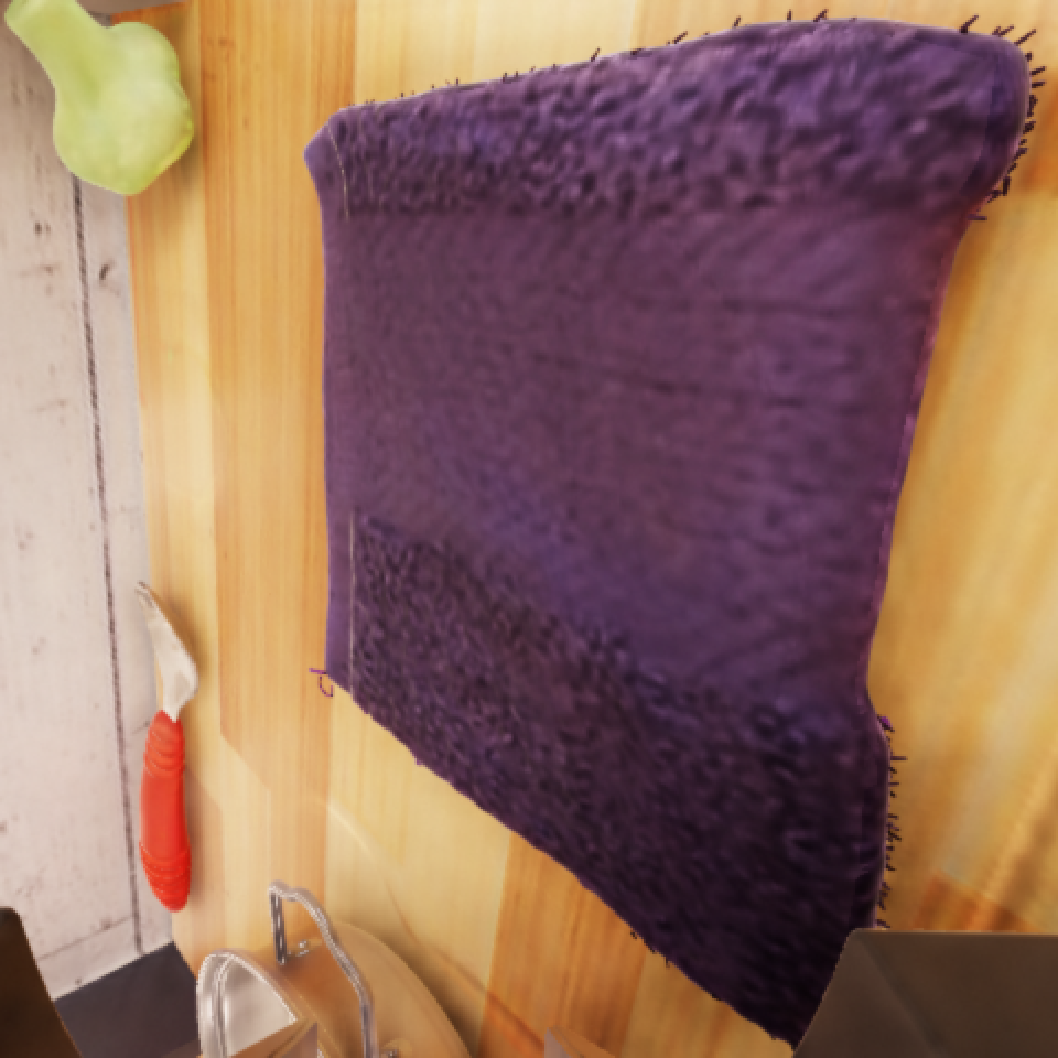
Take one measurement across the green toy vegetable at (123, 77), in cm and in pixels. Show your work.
Physical span ≈ 2.8 cm
Opposite edges: (55, 105), (177, 57)
Span in the image = sqrt((177 - 55)^2 + (105 - 57)^2) = 131 px
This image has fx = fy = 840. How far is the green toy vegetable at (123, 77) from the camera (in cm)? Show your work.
Distance from the camera = focal length * physical span / span in the image = 840 * 2.8 / 131 = 18.0 cm
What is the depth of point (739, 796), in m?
0.090
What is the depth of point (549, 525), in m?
0.107
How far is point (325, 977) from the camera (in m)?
0.179
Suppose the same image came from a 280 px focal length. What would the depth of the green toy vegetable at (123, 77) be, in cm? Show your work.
Distance from the camera = focal length * physical span / span in the image = 280 * 2.8 / 131 = 6.0 cm
